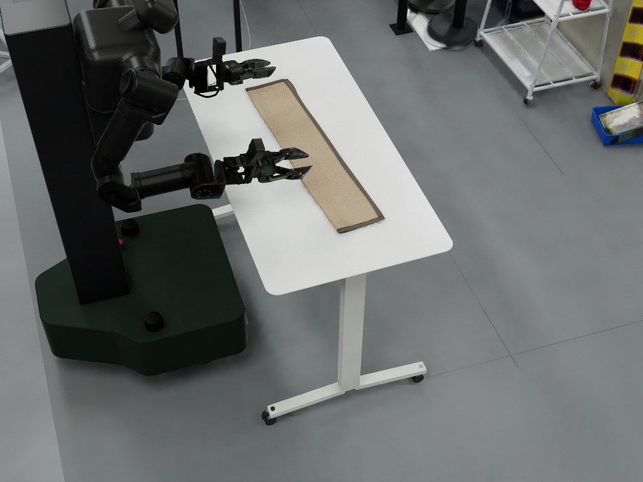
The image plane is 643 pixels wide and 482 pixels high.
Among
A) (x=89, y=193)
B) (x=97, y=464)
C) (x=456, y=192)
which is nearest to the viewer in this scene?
(x=89, y=193)

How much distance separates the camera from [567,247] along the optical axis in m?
4.013

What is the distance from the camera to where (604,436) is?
3374 millimetres

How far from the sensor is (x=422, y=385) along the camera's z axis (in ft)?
11.535

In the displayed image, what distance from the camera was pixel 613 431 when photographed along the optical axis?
338.9 cm

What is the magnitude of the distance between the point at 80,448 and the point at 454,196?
192.1cm

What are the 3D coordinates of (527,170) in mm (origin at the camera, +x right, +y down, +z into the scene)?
(938, -321, 4347)

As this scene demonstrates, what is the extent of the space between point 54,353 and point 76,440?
32.4 cm

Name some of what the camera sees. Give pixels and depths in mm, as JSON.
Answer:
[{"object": "rack", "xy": [547, 48], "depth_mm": 4447}, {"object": "long brown strip", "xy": [282, 119], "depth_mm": 3322}]

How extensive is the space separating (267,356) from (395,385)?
491 mm

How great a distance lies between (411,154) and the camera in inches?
173.76

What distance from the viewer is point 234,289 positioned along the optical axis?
340.0 cm

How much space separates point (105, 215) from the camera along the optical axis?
121.45 inches

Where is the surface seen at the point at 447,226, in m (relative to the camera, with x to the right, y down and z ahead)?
(0.539, -0.063, 4.092)

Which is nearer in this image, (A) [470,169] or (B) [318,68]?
(B) [318,68]

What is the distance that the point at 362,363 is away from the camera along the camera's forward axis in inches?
141.03

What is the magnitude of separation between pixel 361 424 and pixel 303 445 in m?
0.223
